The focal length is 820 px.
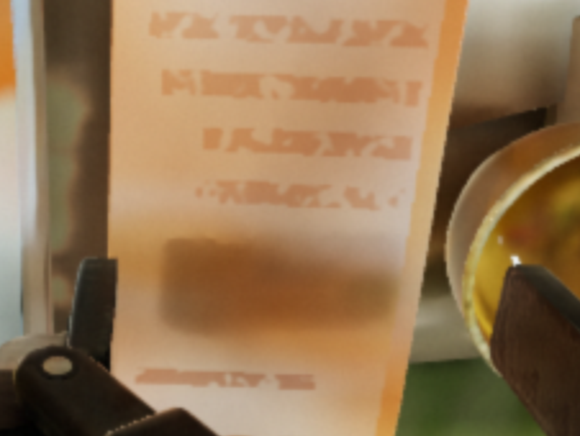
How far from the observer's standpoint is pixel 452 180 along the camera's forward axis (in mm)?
254

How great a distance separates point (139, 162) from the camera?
168 mm

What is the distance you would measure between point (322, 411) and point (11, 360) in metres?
0.09

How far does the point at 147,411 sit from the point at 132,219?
0.243 feet

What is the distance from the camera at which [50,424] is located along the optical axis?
10.3 cm

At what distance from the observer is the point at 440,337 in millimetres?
274

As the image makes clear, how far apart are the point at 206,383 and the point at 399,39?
8.5 centimetres

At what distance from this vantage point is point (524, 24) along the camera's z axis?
0.23 metres

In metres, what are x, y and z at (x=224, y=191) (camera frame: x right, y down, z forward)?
(-0.014, -0.006, 0.173)

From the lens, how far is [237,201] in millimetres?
174

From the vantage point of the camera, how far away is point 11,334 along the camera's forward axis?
15.8 cm

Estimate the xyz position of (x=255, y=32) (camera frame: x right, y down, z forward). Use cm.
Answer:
(-0.7, -3.6, 16.2)

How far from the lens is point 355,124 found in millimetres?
172

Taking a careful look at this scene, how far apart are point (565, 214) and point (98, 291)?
150 millimetres

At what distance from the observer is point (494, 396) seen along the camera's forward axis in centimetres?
25.9

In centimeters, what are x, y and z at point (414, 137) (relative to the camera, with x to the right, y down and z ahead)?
(2.4, -1.6, 17.5)
